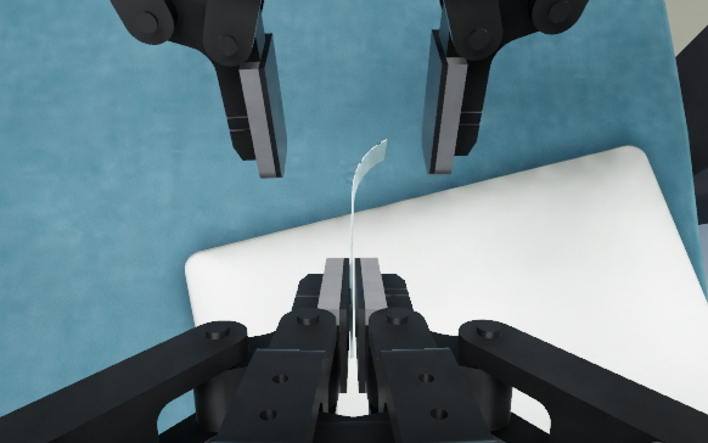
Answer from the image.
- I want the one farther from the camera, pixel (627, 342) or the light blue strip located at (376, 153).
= pixel (627, 342)
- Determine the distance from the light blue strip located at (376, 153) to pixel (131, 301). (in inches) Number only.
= 9.3
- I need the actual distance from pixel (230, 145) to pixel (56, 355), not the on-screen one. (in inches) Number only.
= 6.8
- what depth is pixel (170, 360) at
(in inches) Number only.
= 3.9
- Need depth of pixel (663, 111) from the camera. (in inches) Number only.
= 14.9
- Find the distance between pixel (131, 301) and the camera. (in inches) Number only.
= 13.5
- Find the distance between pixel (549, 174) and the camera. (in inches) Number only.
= 13.7
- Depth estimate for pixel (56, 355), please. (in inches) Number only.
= 13.1
